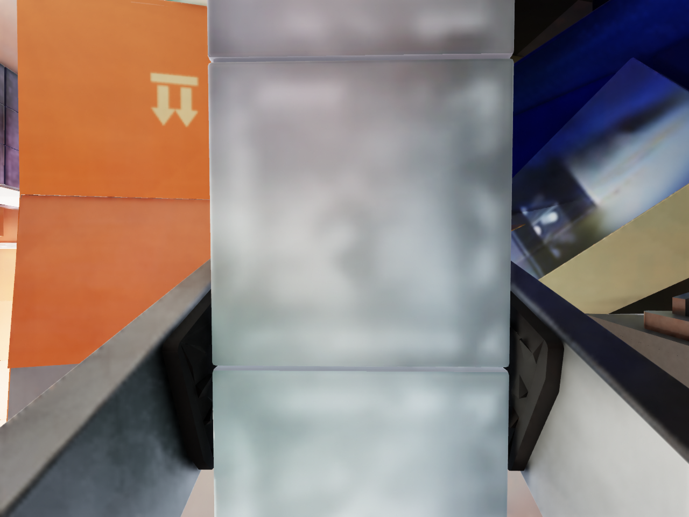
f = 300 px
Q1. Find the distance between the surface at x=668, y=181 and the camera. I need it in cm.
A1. It's 60.5 cm away.

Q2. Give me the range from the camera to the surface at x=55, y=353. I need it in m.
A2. Roughly 0.218 m from the viewpoint.

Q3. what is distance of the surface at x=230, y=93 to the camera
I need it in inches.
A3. Its depth is about 1.7 in.

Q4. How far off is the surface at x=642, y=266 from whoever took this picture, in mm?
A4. 579 mm.

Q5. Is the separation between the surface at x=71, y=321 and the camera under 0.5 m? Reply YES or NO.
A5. YES

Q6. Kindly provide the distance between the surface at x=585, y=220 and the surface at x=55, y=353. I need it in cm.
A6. Estimated: 95.8 cm.

